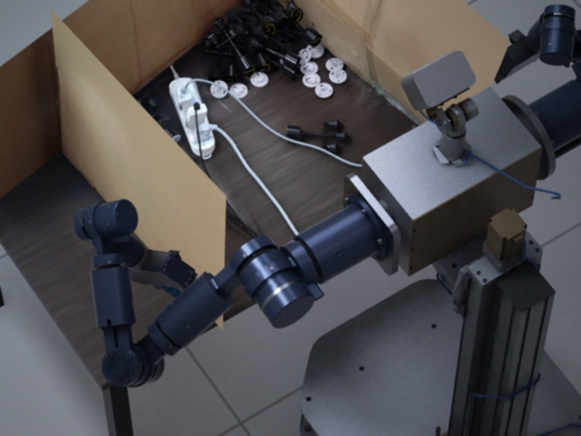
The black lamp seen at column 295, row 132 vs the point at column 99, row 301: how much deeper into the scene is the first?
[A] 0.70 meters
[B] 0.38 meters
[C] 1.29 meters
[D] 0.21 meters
A

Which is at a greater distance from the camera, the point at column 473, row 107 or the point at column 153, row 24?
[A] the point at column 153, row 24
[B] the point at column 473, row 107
A

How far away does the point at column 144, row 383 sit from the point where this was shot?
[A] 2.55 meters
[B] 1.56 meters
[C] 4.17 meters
C

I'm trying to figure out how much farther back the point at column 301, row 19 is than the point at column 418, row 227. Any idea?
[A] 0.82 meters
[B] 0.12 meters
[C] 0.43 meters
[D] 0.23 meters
A

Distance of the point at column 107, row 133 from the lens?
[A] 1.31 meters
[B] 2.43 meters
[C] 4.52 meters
C

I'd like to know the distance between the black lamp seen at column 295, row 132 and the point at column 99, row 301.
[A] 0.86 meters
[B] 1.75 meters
A

